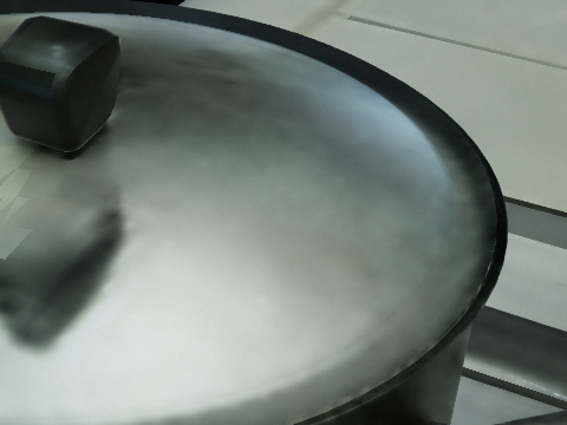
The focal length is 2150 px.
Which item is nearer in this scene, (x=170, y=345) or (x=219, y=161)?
(x=170, y=345)

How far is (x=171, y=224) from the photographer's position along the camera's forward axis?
0.361m

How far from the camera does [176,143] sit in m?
0.381

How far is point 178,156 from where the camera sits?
37.7 centimetres

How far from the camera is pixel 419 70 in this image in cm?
63.0

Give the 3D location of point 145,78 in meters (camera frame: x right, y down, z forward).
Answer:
(-0.026, -0.025, 0.403)

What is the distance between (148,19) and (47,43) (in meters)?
0.080

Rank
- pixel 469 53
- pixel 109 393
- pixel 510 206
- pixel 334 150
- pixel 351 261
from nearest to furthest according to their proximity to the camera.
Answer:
pixel 109 393 < pixel 351 261 < pixel 334 150 < pixel 510 206 < pixel 469 53

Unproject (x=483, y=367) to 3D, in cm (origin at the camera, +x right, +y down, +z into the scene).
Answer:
(4.7, 3.7, 51.0)

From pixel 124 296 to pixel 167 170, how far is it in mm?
34

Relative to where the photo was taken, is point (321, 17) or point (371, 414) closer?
point (371, 414)

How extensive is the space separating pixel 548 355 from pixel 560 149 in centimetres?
9.7

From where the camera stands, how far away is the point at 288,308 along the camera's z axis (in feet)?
1.151

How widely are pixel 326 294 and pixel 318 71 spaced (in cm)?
8.2

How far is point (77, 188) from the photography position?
0.366 metres

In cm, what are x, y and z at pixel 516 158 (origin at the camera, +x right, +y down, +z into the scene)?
(6.3, -1.5, 58.4)

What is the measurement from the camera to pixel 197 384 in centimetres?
33.6

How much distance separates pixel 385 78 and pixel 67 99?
0.300 ft

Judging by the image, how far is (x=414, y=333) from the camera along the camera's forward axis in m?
0.354

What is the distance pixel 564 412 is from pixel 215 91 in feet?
0.357

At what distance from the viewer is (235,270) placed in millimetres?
355

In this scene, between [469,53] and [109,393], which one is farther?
[469,53]

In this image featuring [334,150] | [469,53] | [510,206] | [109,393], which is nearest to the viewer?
[109,393]
